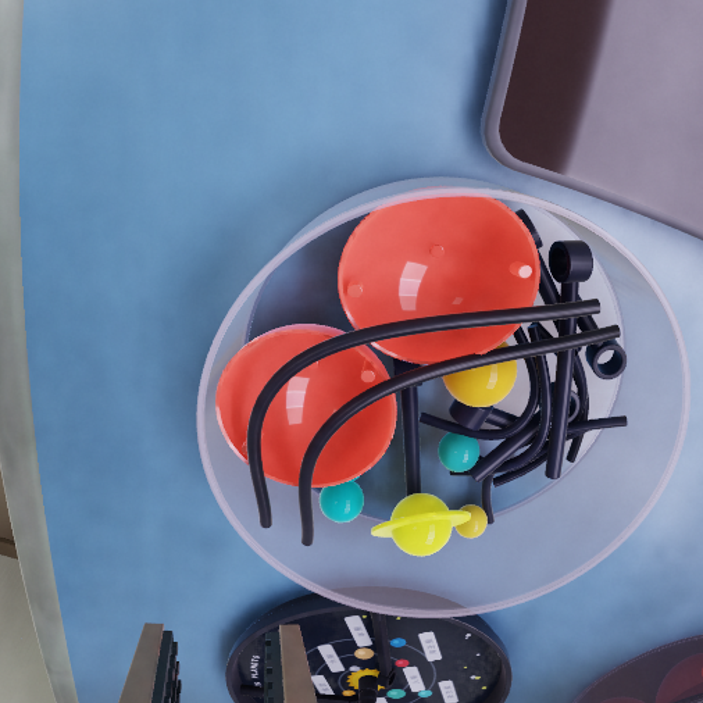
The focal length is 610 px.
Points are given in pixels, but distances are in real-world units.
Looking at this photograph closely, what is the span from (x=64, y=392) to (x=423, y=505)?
0.121 meters

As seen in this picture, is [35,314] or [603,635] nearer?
[35,314]

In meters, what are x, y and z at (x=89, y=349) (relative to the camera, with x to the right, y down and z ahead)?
(-0.081, -0.002, 0.177)

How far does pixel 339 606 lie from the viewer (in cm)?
20.8

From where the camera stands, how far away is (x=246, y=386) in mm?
164

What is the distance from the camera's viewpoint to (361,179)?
0.154 m

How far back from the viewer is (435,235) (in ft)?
0.502

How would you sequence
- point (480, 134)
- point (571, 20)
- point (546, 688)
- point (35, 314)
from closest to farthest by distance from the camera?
point (571, 20) < point (480, 134) < point (35, 314) < point (546, 688)

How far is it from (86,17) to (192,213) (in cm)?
6.2

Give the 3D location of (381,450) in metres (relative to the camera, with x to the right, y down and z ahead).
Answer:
(0.008, 0.026, 0.158)

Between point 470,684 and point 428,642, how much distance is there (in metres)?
0.040

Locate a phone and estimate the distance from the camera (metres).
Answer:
(606, 116), 0.135 metres

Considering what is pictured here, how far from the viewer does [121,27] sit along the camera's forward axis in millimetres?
134

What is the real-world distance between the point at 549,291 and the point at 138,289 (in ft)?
0.377

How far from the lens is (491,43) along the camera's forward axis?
0.137 metres

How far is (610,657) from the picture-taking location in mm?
241

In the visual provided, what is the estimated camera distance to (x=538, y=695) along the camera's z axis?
0.835ft

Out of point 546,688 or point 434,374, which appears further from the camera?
point 546,688
